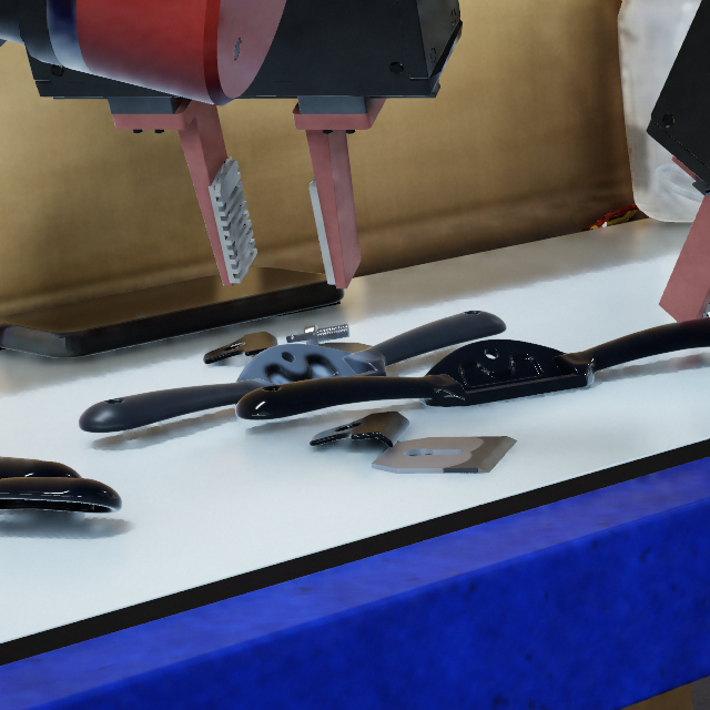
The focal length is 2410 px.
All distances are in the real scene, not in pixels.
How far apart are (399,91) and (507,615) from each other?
0.603ft

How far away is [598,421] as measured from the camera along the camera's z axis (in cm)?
83.1

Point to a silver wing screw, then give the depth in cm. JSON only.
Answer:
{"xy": [314, 335], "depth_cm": 100.1}

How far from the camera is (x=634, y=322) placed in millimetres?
1009

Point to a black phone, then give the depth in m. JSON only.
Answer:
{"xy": [226, 305], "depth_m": 1.066}

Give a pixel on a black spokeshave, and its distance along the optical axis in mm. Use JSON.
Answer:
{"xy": [123, 409], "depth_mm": 848}

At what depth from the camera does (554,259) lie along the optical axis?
1.195 metres

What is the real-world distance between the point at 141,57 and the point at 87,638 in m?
0.242

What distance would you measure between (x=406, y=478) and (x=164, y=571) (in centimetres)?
11.4

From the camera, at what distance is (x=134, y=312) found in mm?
1060

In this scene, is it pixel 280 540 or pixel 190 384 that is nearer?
pixel 280 540

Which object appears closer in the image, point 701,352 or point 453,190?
point 701,352

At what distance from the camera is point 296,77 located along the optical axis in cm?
78.3

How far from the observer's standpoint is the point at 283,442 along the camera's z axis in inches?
32.97

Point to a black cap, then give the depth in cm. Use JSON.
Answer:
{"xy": [392, 428], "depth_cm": 81.8}

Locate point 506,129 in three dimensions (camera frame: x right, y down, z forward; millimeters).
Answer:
(80, -119, 1268)

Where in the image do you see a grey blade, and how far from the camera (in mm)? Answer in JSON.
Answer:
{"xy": [473, 460], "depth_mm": 778}

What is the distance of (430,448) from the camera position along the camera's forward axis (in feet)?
2.623

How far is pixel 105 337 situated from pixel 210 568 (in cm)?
35.7

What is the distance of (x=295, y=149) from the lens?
118.2cm

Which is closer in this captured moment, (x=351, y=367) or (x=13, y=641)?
(x=13, y=641)

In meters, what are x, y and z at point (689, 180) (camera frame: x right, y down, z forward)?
(0.177, -0.092, 1.272)
